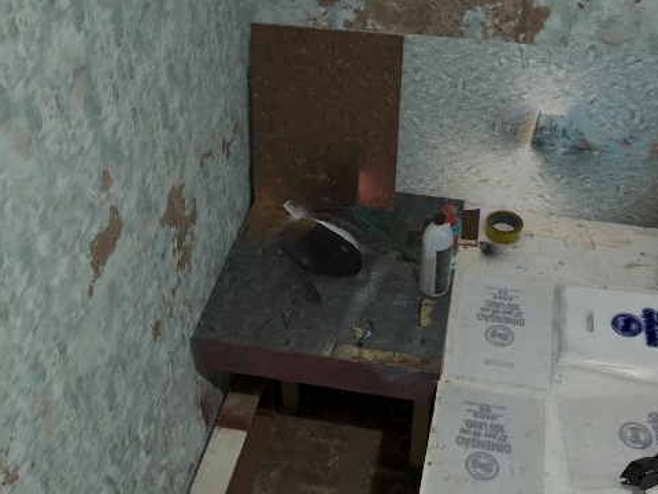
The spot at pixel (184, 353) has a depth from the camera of 2.43 metres.
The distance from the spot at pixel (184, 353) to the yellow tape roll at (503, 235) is 1.07 metres.
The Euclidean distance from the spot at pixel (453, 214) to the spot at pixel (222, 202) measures 0.72 metres.
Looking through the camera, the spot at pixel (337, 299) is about 2.48 metres away.
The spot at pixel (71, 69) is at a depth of 1.57 metres.
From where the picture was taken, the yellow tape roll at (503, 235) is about 2.65 metres away.
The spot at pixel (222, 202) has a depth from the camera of 2.60 metres.
